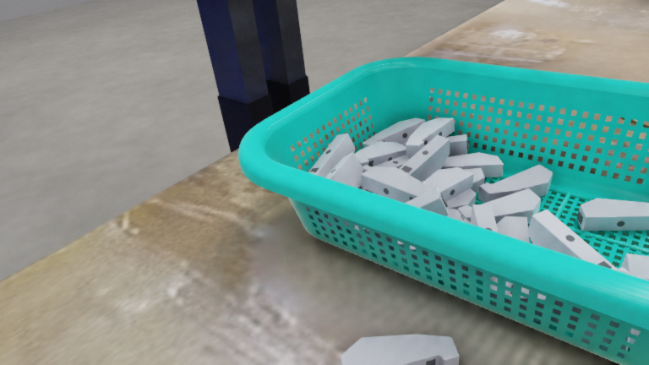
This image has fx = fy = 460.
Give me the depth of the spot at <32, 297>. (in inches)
approximately 8.7 inches
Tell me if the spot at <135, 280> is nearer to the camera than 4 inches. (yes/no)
no
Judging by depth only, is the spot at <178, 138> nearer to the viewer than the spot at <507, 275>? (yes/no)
no
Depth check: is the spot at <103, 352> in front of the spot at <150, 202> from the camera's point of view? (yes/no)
yes
